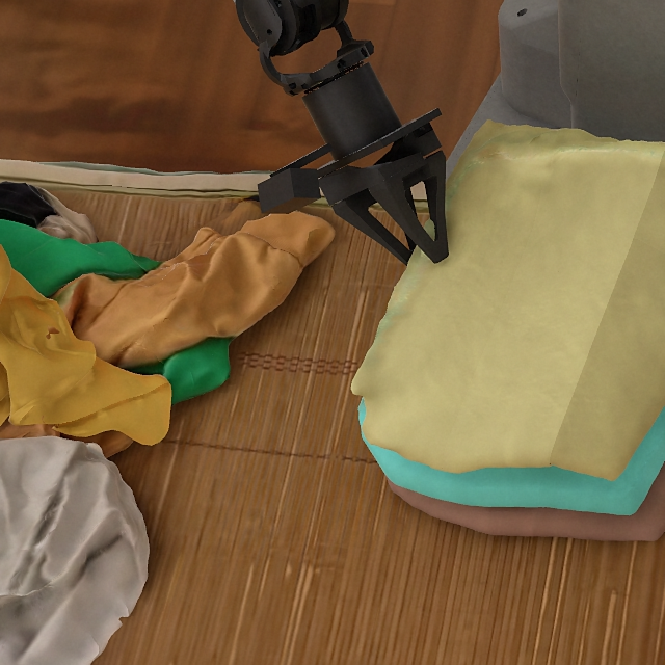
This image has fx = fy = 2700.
How much distance lies between the spot at (92, 345) and the spot at (453, 432), point to point?
Options: 1.15 m | 0.60 m | 0.32 m | 2.19 m
Answer:
0.32 m
Based on this photo, what's the distance between the spot at (498, 154) and the spot at (1, 183)?
Options: 0.44 m | 0.16 m | 0.26 m | 0.09 m
Answer:
0.44 m
Is the spot at (496, 249) in excess of 0.92 m from the lens?
Options: Yes | No
Answer:
Yes
Looking at this photo, what's the depth of the spot at (92, 345)?
Options: 4.03 m | 15.15 m | 7.82 m | 2.08 m
Answer:
2.08 m
How far off is the spot at (1, 183) from whoever took this picture?
Options: 1.11 m | 0.55 m | 4.45 m | 2.22 m
Answer:
2.22 m
What depth does the camera see the spot at (604, 201) at?
Options: 3.53 m | 1.14 m | 2.01 m | 0.65 m
Answer:
2.01 m
